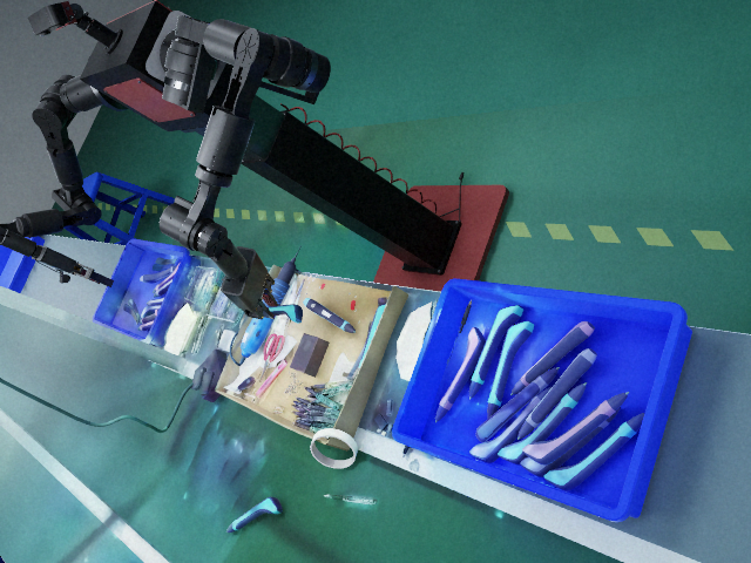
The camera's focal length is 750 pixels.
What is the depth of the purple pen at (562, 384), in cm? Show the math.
Physical size: about 17.1 cm
Edge pixels: (518, 434), (593, 350)
Size in the image = sqrt((593 - 518)^2 + (434 - 350)^2) = 113 px
Distance = focal length * physical size / size in the image = 750 * 17.1 / 113 = 113.5 cm
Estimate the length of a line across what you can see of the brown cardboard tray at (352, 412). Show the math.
Physical size: about 33.7 cm
Edge pixels: (280, 424), (335, 280)
Size in the image = sqrt((335 - 280)^2 + (424 - 280)^2) = 154 px
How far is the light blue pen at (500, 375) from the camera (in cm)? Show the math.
Physical size: about 15.3 cm
Edge pixels: (487, 407), (524, 321)
Size in the image = sqrt((524 - 487)^2 + (407 - 321)^2) = 94 px
Distance = focal length * physical size / size in the image = 750 * 15.3 / 94 = 122.1 cm
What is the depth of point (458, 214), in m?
2.525
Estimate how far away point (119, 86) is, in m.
1.842
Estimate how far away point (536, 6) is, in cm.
273.2
